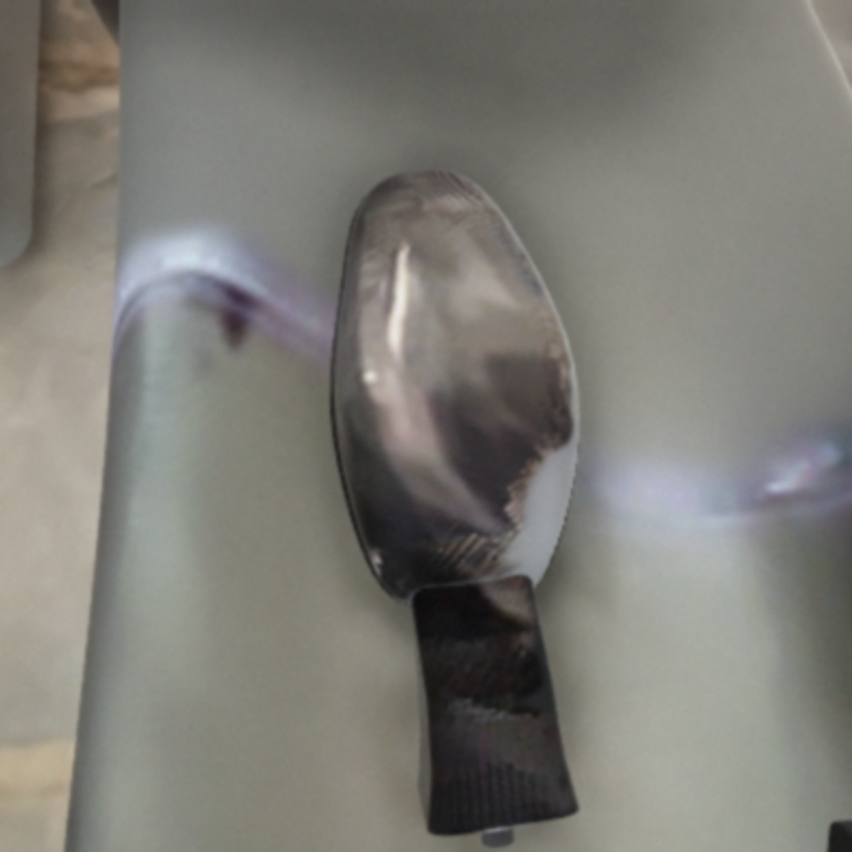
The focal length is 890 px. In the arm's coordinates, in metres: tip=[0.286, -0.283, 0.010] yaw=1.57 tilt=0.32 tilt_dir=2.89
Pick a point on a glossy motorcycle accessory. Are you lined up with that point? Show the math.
Glossy motorcycle accessory: at (439, 403)
Going straight down, the gripper lands at: (460, 666)
Error right in the picture ≈ -0.003 m
Error up in the picture ≈ 0.057 m
Picture right, in the arm's axes = (cos(yaw), sin(yaw)) = (cos(1.57), sin(1.57)) = (0.001, 1.000)
Picture up, in the arm's axes = (-sin(yaw), cos(yaw)) = (-1.000, 0.001)
Move = error right × picture right + error up × picture up = -0.003 × (0.001, 1.000) + 0.057 × (-1.000, 0.001) = (-0.057, -0.003) m
Target = tip + move = (0.286, -0.283) + (-0.057, -0.003) = (0.229, -0.286) m
Length of the move = √((-0.057)² + (-0.003)²) = 0.057 m
Lined up (within 0.02 m)? 0.057 ≥ 0.02, so no
